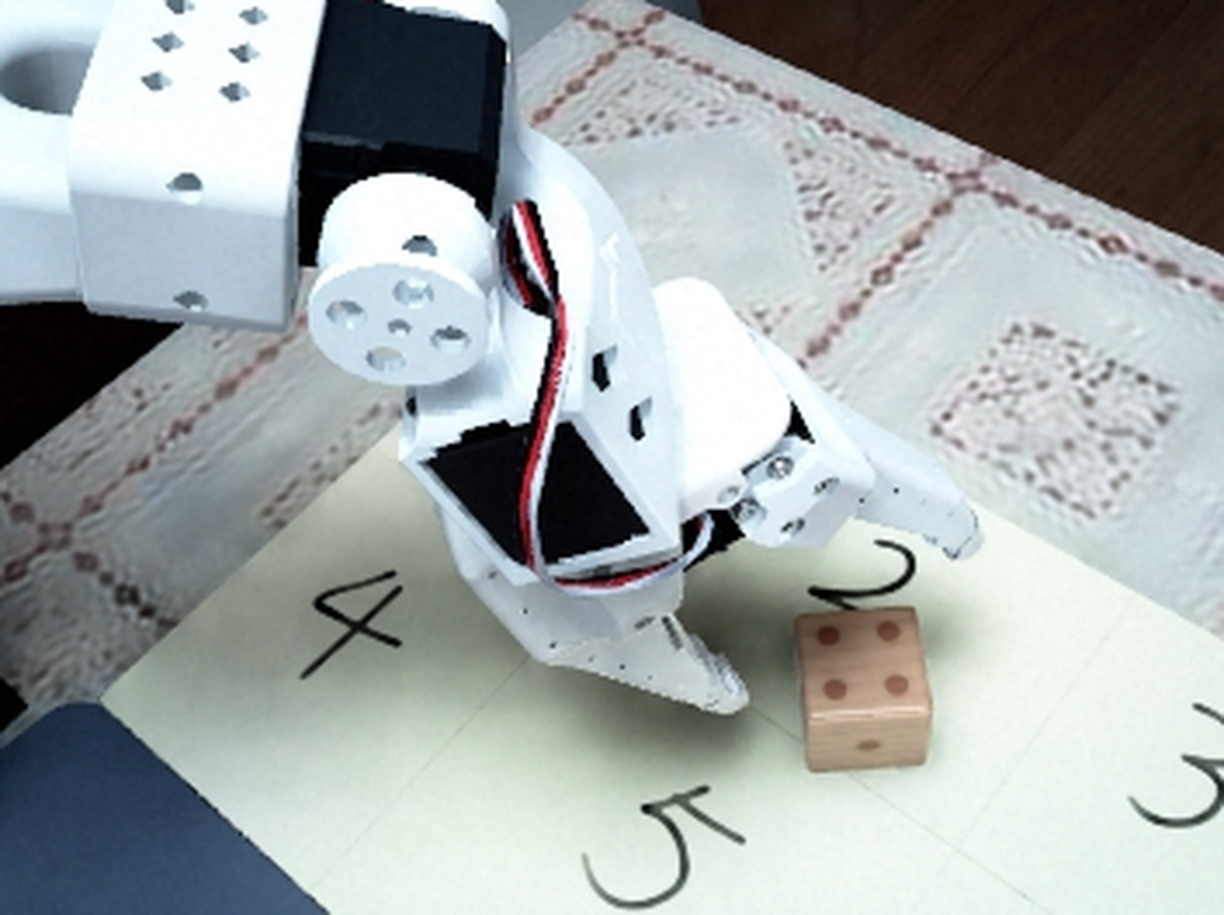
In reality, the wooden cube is 0.030 m wide.
